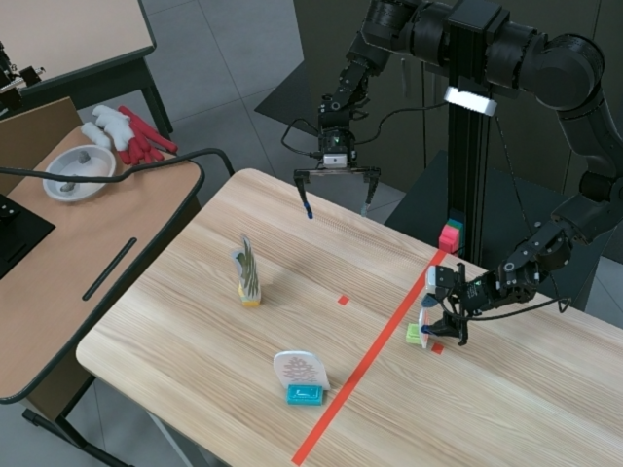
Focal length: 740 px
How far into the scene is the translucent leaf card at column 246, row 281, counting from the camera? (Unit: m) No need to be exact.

1.4m.

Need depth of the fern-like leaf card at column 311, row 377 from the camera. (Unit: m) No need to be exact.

1.3m.

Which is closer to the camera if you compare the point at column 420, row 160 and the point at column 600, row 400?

The point at column 600, row 400.

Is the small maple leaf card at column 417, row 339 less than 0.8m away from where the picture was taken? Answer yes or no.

No.

